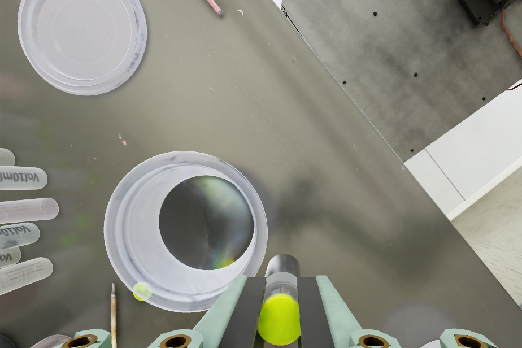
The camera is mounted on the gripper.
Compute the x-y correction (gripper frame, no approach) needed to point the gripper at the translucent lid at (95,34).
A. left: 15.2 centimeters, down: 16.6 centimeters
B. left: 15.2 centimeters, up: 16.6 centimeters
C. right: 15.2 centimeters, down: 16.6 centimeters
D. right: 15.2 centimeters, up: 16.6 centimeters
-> B
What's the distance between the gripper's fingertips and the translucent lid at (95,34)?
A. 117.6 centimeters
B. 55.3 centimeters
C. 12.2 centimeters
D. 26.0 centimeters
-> D
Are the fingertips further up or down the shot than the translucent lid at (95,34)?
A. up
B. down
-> B
